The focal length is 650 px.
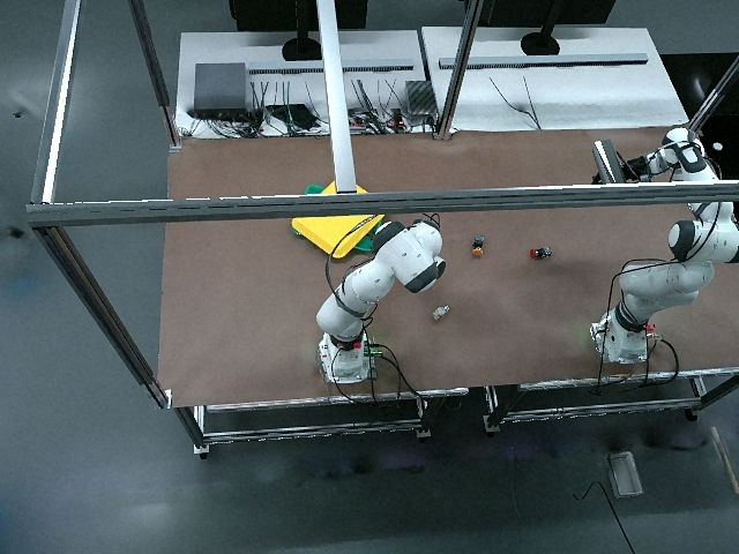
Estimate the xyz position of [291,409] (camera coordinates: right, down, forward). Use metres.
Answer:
(-0.363, 0.615, 3.029)

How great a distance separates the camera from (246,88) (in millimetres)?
2992

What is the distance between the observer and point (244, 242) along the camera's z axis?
258.2 cm

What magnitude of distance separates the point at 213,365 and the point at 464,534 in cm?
134.9

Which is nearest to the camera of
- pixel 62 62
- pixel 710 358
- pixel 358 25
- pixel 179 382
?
pixel 62 62

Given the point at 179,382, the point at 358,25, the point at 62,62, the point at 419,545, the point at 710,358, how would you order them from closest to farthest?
the point at 62,62
the point at 179,382
the point at 710,358
the point at 419,545
the point at 358,25

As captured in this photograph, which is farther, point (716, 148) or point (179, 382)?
point (716, 148)

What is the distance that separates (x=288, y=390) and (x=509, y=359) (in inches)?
32.42

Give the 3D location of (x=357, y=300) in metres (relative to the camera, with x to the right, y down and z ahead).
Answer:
(-0.036, 0.070, 1.912)

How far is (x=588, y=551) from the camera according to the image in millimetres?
2819

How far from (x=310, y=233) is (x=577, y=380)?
1.159 m

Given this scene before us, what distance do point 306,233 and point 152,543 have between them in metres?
1.439

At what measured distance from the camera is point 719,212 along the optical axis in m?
1.872

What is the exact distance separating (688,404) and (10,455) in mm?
3039

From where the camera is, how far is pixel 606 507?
9.568ft

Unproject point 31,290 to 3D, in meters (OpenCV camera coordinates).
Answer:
(-1.673, 0.066, 3.225)

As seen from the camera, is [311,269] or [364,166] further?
[364,166]

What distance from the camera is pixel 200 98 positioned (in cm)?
284.8

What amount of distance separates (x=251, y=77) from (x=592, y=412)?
219.2 cm

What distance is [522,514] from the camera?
2874 millimetres

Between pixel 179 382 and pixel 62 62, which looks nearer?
pixel 62 62

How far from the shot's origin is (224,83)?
9.523 feet

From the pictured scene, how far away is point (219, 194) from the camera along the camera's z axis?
2688 mm
